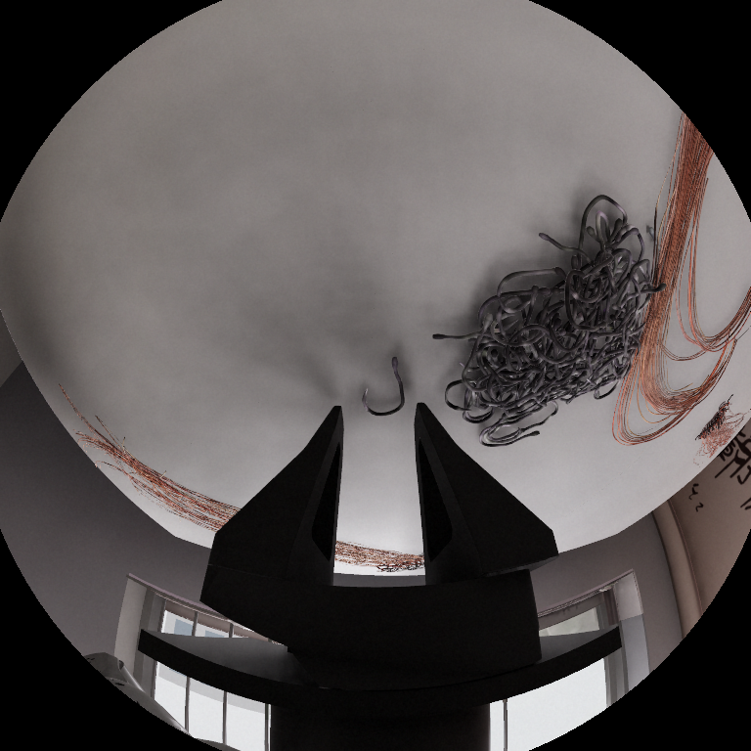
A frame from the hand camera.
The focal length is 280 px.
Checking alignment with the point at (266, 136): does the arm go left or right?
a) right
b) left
b
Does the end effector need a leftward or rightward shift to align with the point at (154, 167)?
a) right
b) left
b
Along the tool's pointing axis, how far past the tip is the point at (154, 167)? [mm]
9 millimetres.
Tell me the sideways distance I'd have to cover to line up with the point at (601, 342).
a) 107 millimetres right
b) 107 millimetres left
a
